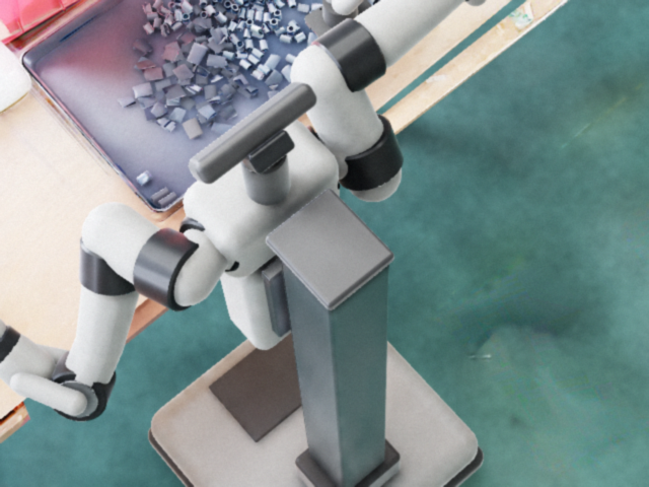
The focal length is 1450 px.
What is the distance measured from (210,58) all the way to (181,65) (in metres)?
0.051

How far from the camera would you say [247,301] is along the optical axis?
6.665 ft

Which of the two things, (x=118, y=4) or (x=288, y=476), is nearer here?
(x=118, y=4)

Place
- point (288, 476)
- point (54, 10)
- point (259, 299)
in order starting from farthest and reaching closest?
point (288, 476), point (54, 10), point (259, 299)

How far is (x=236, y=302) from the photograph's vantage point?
209.4 centimetres

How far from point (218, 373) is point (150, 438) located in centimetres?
19.9

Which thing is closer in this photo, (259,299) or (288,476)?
(259,299)

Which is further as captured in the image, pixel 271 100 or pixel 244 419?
pixel 244 419

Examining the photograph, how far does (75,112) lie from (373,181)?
2.363 feet

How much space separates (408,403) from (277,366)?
10.44 inches

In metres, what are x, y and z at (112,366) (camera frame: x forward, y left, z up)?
(2.022, 0.296, -0.172)

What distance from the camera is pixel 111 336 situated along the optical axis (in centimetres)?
197.8

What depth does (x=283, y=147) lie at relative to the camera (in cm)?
176.0

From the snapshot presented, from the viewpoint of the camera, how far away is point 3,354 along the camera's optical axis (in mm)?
2018

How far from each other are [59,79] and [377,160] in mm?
783

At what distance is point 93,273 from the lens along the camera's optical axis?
1917mm

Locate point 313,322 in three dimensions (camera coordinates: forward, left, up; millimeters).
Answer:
(1929, 14, -105)

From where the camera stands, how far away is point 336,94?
6.085 ft

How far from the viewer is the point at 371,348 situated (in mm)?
2066

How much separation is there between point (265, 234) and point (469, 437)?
1.044 metres

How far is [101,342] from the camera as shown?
198.2cm

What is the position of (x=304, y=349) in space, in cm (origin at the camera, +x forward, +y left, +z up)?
(209.3, 2.9, -15.3)

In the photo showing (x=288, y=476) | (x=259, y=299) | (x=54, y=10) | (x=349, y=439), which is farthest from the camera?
(x=288, y=476)
